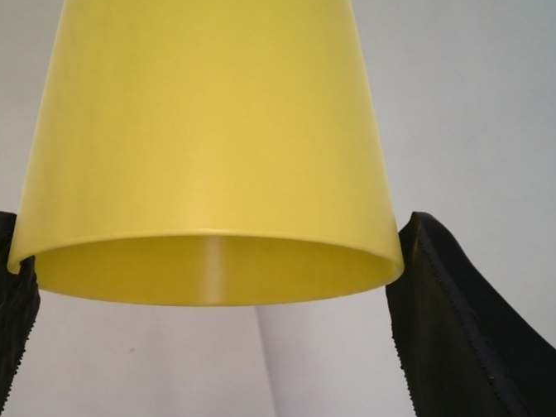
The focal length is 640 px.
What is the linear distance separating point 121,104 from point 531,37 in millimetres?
295

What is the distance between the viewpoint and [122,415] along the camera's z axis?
37.5 centimetres

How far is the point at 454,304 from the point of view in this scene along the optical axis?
10.1 cm

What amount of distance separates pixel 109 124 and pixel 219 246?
6.9 centimetres

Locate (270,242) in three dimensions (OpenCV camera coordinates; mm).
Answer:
(-2, 9, 160)

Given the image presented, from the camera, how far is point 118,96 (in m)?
0.100

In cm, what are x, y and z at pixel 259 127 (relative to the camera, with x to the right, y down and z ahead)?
(-0.3, -1.2, 9.8)

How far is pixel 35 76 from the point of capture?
369 millimetres

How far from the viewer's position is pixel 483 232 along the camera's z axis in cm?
36.5

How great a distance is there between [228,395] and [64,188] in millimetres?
370

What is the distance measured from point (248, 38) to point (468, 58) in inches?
11.23

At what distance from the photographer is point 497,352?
9.1 cm

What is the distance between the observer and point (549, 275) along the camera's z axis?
13.60 inches

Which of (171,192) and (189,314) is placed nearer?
(171,192)

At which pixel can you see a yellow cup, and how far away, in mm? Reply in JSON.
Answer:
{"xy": [220, 148], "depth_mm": 95}

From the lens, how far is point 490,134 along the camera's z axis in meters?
0.358

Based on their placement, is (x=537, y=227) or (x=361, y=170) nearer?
(x=361, y=170)

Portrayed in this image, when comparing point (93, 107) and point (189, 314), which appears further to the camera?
point (189, 314)
